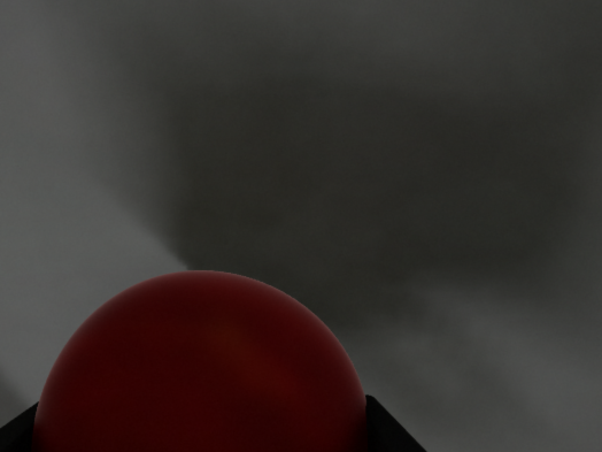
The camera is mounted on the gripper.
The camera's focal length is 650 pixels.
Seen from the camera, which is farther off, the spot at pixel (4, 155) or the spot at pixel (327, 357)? the spot at pixel (4, 155)
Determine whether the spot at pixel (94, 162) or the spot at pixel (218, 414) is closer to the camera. the spot at pixel (218, 414)
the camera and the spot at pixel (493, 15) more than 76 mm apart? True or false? true
